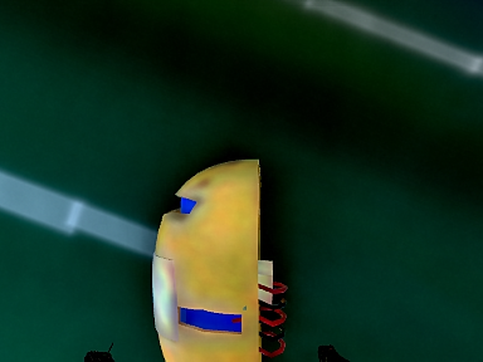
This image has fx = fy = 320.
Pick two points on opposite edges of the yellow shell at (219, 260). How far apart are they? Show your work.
True size ≈ 3.9 cm
Edges: (153, 260), (267, 260)
Size in the image = 267 - 153 = 114 px
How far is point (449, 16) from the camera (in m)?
0.119
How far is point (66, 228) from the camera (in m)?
0.123
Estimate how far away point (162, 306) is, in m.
0.104
